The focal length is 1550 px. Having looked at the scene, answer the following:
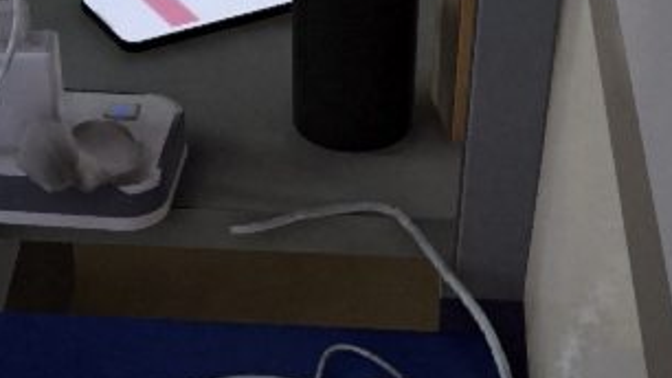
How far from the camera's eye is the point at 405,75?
0.807 metres

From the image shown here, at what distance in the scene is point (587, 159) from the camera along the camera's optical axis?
1.772 feet

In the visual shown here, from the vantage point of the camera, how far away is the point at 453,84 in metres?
0.815

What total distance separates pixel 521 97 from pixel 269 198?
0.530ft

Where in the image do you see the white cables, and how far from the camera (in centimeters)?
[374,207], 77.1 centimeters

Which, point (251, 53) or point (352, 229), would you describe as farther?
point (251, 53)

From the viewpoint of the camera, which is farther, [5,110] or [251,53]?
[251,53]

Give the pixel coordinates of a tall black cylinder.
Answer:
(367,108)

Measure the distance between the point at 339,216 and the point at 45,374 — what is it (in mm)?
174

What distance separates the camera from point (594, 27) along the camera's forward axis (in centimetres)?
55.0

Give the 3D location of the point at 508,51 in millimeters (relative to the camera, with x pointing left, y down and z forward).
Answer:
(-74, -59, 668)

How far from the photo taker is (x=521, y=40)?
66.5 cm

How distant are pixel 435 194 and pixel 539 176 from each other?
9.5 cm

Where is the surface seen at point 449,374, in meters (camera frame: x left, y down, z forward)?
(-0.050, 0.082, 0.684)

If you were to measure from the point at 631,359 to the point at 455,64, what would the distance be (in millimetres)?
404

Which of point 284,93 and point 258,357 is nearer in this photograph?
point 258,357

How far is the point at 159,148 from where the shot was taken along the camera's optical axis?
77.1 cm

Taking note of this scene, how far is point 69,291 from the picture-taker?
5.848 ft

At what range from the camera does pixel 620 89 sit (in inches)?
19.78
